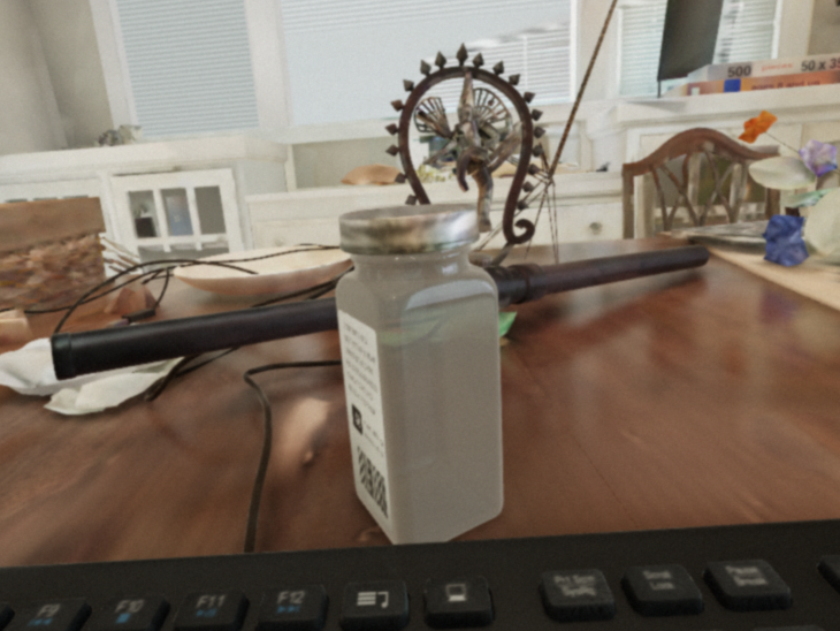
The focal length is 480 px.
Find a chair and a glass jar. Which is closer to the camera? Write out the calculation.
Chair: pixel (714, 145), depth ~ 130.7 cm
Glass jar: pixel (441, 378), depth ~ 14.3 cm
Comparison: 14.3 < 130.7
Answer: glass jar
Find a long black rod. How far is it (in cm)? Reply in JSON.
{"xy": [308, 317], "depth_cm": 25.9}
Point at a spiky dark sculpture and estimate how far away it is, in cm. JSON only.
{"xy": [467, 136], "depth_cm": 42.2}
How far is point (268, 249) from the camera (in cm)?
68.7
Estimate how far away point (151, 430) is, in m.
0.247
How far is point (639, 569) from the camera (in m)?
0.111
